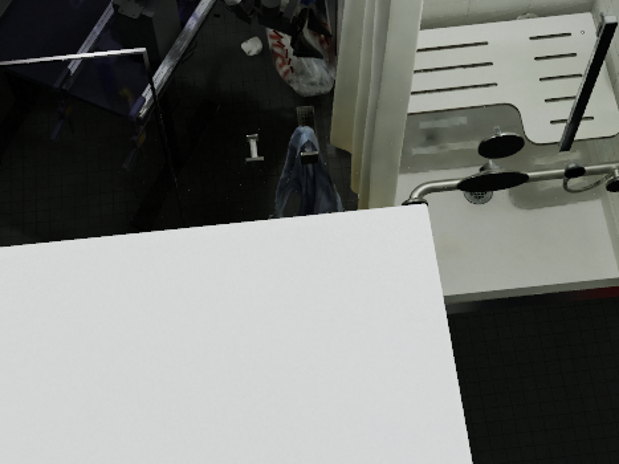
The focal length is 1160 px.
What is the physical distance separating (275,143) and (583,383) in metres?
1.52

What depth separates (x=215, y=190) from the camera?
4596 mm

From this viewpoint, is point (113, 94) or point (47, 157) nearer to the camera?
point (113, 94)

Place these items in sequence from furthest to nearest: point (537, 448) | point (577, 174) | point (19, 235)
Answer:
point (19, 235) > point (537, 448) > point (577, 174)

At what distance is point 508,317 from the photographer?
4350 mm

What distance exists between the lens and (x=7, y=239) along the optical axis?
14.794 ft

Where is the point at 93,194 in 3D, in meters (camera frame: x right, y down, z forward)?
(-0.858, -0.150, 4.593)

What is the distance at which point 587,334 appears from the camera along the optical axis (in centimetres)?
431.8

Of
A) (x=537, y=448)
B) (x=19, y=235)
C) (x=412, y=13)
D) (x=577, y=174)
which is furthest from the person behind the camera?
(x=19, y=235)

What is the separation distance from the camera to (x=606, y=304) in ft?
14.34

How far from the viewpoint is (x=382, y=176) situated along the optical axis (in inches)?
154.92

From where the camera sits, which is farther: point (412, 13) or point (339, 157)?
point (339, 157)

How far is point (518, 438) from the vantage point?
4149 mm

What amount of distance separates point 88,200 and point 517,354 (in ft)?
5.78

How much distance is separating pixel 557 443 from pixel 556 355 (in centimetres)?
32.8

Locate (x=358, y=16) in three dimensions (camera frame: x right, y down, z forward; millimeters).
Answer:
(160, -705, 3803)

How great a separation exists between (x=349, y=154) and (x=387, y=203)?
0.61 m

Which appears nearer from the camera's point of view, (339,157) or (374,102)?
(374,102)

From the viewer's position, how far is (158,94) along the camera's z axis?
145.04 inches

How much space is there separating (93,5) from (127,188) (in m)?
0.96

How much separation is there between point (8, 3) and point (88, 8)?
264 mm

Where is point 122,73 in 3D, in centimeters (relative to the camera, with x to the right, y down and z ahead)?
(-60.1, -51.0, 372.0)

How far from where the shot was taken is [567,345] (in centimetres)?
430.0
